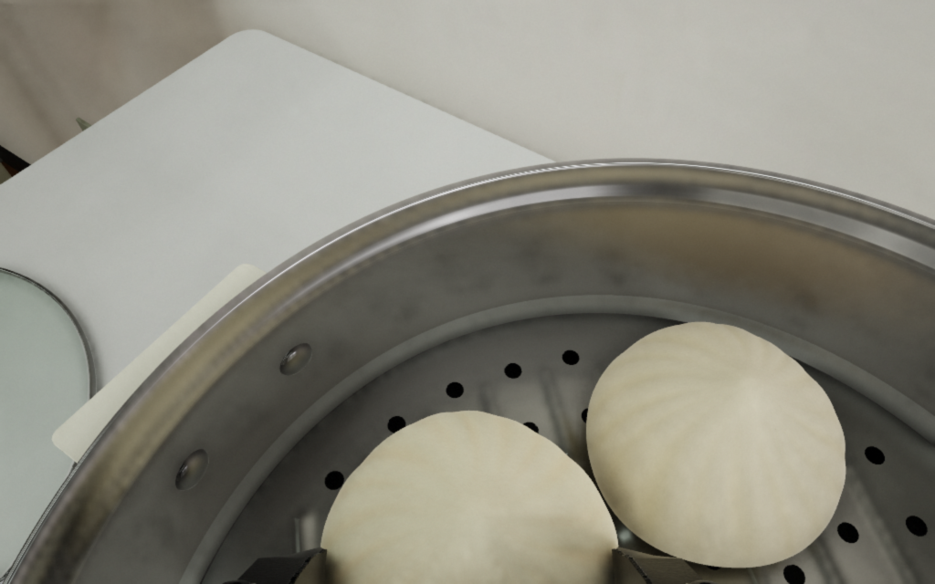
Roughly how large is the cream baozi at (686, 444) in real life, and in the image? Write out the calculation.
Actual size ≈ 7.7 cm
Edges: (587, 444), (845, 444)
Size in pixels = 845 − 587 = 258 px
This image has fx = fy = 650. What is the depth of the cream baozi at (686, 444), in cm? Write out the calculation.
Depth = focal length × actual size / size in pixels = 650 × 7.7 / 258 = 19.4 cm
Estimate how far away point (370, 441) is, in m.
0.234
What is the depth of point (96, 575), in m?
0.156
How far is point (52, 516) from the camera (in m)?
0.141
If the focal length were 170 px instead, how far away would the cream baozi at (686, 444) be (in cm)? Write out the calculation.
Depth = focal length × actual size / size in pixels = 170 × 7.7 / 258 = 5.1 cm
